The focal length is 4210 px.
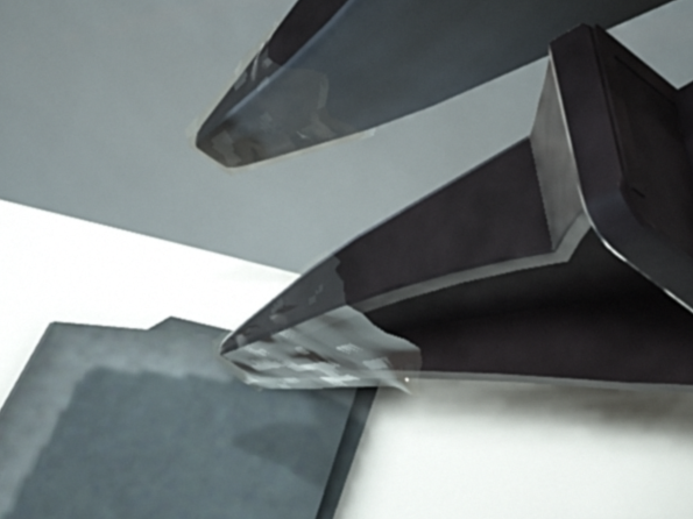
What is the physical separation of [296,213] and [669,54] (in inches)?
5.40

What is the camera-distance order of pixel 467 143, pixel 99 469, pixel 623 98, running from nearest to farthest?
1. pixel 623 98
2. pixel 99 469
3. pixel 467 143

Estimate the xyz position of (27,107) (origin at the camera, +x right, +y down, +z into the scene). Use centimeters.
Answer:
(-8.3, -4.0, 109.6)

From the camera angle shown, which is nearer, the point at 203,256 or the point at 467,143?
the point at 203,256

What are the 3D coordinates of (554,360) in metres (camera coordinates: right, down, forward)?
(0.025, 0.012, 0.506)

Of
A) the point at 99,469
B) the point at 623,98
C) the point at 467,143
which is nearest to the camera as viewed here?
the point at 623,98

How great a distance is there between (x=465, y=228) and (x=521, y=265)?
0.010 metres

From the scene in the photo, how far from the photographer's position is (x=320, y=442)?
529 millimetres

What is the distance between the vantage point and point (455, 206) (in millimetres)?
488

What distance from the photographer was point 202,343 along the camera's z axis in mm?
537

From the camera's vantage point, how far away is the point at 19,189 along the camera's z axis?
112.6cm

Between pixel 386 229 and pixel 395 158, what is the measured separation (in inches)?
22.36

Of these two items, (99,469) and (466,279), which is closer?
(466,279)

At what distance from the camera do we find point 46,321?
550 mm

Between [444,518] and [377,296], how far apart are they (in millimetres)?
48

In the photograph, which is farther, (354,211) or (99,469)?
(354,211)

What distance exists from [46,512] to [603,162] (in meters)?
0.103

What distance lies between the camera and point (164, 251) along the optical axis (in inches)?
21.96

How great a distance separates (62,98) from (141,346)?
21.90 inches

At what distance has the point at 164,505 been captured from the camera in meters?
0.521

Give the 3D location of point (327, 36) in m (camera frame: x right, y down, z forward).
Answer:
(-0.002, -0.028, 0.523)

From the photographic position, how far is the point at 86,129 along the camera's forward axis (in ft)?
3.594

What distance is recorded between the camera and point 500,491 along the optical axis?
0.535 meters
